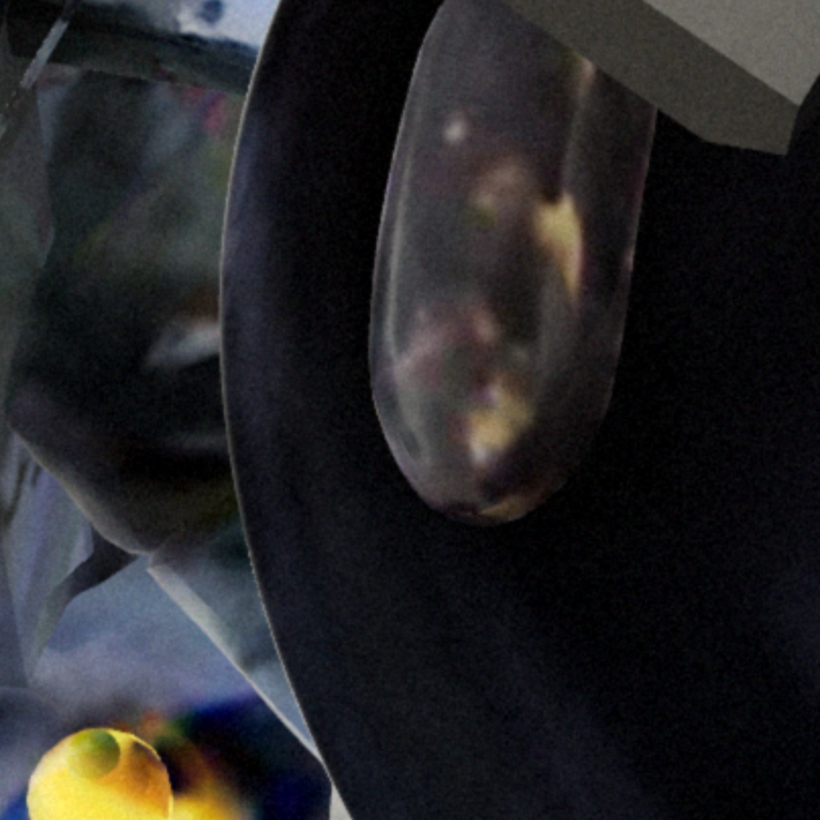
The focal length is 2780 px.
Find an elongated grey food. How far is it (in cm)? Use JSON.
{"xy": [550, 255], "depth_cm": 33.8}
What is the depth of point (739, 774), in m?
0.34
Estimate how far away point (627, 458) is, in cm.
35.6
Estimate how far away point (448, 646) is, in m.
0.34
